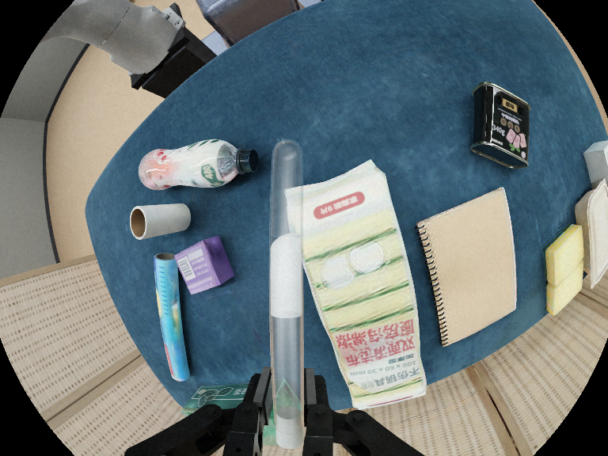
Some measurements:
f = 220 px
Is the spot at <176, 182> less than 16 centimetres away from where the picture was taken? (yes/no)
No.
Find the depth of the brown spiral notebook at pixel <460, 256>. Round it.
25 centimetres.
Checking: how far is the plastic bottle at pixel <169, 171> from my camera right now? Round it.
27 centimetres.
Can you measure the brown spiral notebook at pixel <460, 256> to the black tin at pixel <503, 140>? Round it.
17 centimetres.
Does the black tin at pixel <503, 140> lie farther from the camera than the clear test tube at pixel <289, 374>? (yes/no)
Yes.
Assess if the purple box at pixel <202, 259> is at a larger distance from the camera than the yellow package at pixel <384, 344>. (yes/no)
Yes.
